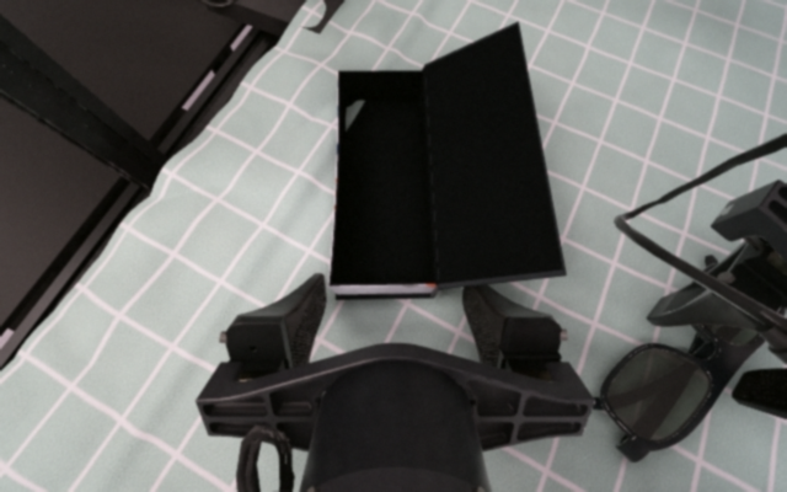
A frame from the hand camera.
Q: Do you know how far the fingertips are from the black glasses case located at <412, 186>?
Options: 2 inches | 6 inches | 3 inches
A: 3 inches
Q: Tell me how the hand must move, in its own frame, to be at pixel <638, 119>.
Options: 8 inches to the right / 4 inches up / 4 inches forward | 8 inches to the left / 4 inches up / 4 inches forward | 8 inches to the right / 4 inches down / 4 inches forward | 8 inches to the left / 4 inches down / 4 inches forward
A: 8 inches to the right / 4 inches up / 4 inches forward
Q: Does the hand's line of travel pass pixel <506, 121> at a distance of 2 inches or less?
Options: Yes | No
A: No
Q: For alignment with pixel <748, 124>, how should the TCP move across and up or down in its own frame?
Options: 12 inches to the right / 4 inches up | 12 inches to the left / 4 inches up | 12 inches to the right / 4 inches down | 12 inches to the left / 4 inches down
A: 12 inches to the right / 4 inches up
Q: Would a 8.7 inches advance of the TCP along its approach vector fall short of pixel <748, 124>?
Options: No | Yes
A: No
